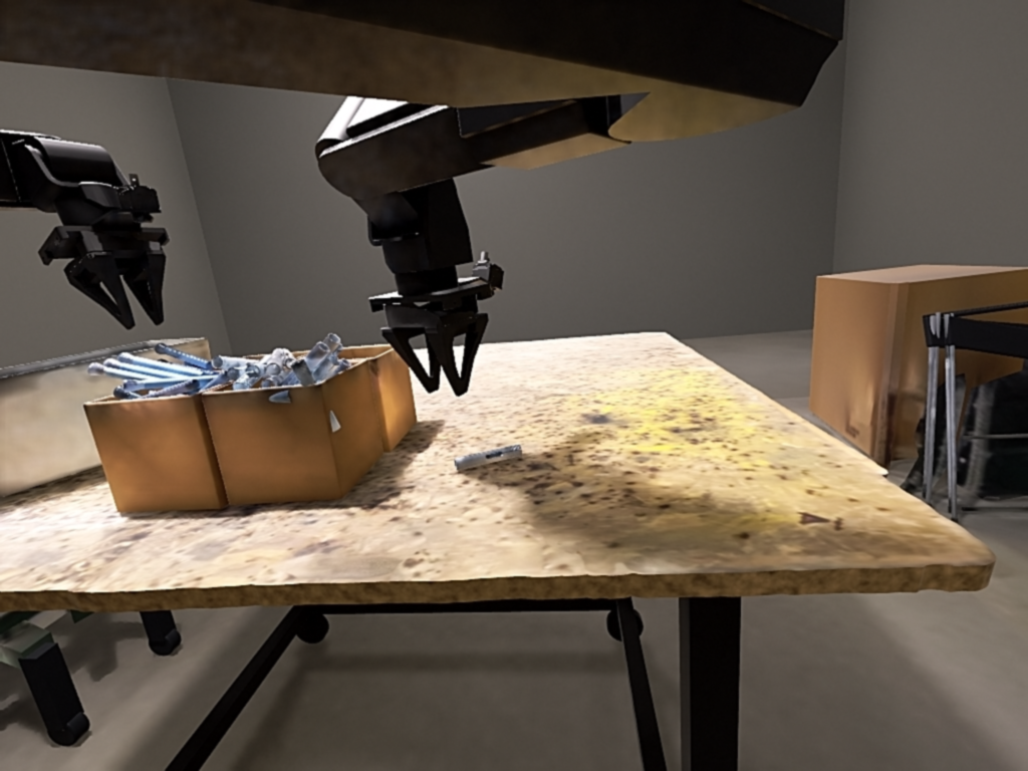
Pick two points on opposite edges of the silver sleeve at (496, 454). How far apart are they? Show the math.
Physical span ≈ 7.0 cm
Endpoints: (454, 464), (521, 449)
Span in pixels = √((521 - 454)² + (464 - 449)²) = 69 px
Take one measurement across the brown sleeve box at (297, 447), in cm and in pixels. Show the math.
Physical span ≈ 11.0 cm
Endpoints: (286, 386), (307, 500)
Span in pixels = √((307 - 286)² + (500 - 386)²) = 116 px
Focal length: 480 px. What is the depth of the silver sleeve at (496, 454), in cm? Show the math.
Distance = focal length · physical span / span in pixels = 480 · 7.0 / 69 = 48.7 cm
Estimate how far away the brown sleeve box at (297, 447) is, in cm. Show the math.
Distance = focal length · physical span / span in pixels = 480 · 11.0 / 116 = 45.5 cm
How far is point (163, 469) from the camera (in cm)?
44.3
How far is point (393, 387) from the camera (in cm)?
57.3
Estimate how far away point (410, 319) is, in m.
0.43
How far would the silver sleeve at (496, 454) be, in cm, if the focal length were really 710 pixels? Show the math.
Distance = focal length · physical span / span in pixels = 710 · 7.0 / 69 = 72.0 cm
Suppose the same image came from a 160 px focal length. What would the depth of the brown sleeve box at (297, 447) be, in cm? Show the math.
Distance = focal length · physical span / span in pixels = 160 · 11.0 / 116 = 15.2 cm
